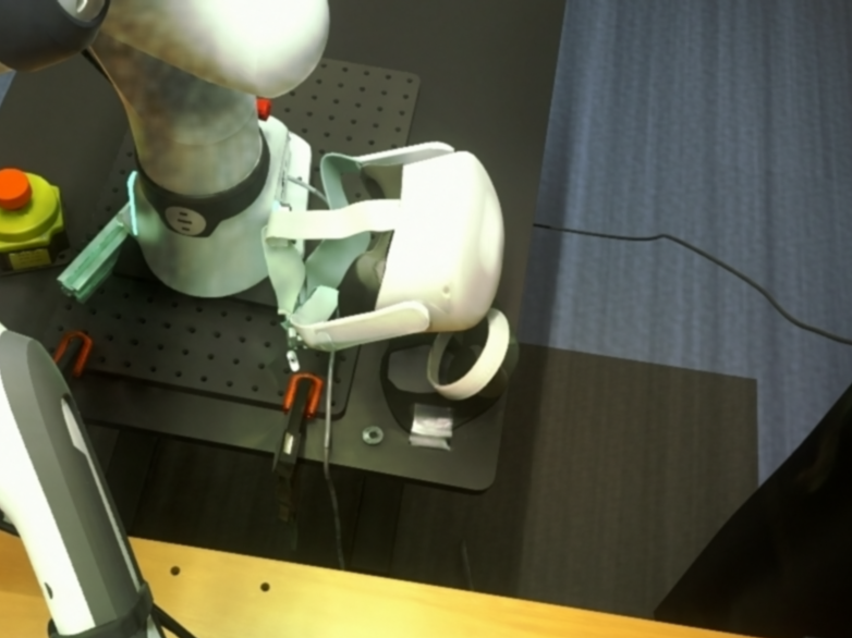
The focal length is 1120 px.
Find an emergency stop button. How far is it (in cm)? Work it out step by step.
Pixel: (36, 223)
Edge pixels: (12, 168), (30, 271)
Apparent span = √((30 - 12)² + (271 - 168)²) = 105 px
Real span ≈ 10.9 cm
Depth = focal length · real span / apparent span = 1120 · 10.9 / 105 = 116.3 cm
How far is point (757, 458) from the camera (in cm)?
203.6
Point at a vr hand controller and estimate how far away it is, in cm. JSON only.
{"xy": [469, 371], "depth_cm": 98.9}
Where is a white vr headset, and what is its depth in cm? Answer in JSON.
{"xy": [400, 283], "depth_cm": 93.4}
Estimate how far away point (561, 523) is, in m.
1.95
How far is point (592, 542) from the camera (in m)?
1.94
